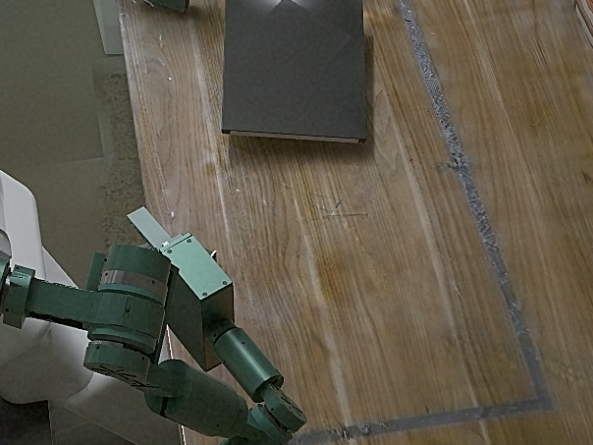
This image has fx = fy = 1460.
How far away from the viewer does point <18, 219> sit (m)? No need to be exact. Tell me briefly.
Its depth is about 2.3 metres.
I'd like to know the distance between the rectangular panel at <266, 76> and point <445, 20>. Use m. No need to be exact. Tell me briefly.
approx 0.4 metres
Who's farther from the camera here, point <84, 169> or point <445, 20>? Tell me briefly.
The farther one is point <84, 169>.
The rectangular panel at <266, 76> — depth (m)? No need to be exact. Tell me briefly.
Somewhere near 2.2 metres.
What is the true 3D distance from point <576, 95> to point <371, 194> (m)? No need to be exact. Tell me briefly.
0.4 metres
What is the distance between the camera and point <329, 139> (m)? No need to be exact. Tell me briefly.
2.2 metres from the camera.
